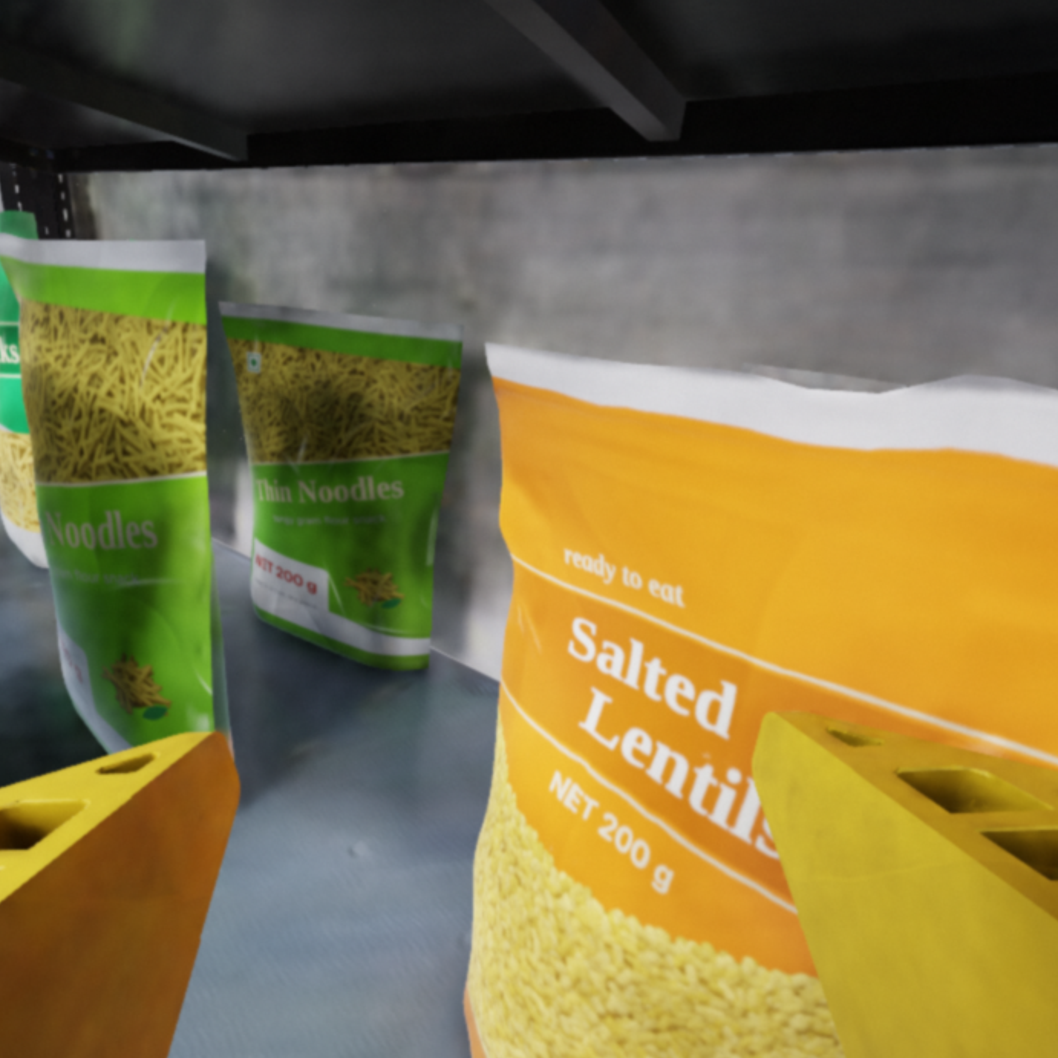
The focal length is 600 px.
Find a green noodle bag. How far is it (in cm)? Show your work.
Location: (305, 403)
Edge pixels: (308, 641), (342, 314)
Size in pixels = sqrt((342 - 308)^2 + (641 - 314)^2) = 329 px
Actual size ≈ 25.0 cm
Depth = focal length * actual size / size in pixels = 600 * 25.0 / 329 = 45.6 cm
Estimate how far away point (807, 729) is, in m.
0.084
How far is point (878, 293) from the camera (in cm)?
31.3
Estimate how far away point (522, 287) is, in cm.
42.8
